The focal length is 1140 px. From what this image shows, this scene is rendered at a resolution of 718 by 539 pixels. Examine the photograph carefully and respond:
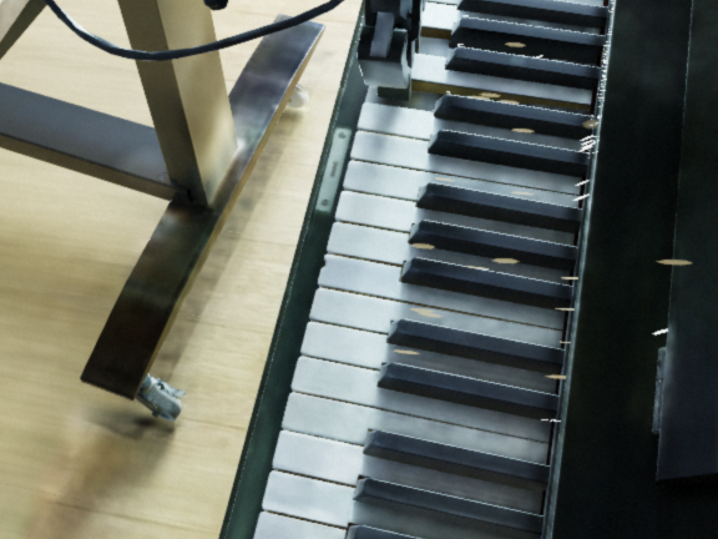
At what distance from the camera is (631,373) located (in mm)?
556

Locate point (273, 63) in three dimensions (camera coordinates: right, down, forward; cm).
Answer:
(-12.1, -29.3, 160.6)

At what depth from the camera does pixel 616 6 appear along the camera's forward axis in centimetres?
70.0

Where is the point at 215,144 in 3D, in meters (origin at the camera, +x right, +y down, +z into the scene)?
(-0.184, -0.160, 1.445)

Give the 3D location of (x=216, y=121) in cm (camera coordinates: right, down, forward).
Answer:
(-18.0, -18.7, 142.6)

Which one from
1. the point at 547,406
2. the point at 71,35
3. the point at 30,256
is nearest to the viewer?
the point at 547,406

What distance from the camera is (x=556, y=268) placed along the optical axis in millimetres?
700

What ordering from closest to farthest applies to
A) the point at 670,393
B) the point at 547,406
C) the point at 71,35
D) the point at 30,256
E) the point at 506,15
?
1. the point at 670,393
2. the point at 547,406
3. the point at 506,15
4. the point at 30,256
5. the point at 71,35

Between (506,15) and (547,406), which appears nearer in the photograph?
(547,406)

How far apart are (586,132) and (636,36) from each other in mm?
84

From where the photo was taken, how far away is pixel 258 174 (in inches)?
65.12

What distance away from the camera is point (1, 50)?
91.9cm

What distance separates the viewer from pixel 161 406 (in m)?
1.422

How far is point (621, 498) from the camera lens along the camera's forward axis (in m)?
0.526

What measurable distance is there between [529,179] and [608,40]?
98mm

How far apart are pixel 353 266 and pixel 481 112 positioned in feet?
0.447

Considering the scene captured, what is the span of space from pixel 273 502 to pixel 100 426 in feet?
2.933

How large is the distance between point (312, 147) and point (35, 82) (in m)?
0.468

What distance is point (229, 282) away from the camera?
1.567m

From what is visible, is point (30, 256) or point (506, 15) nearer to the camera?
point (506, 15)

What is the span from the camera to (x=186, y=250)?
4.769 ft

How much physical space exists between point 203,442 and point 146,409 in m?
0.091

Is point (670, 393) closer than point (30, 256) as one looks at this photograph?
Yes
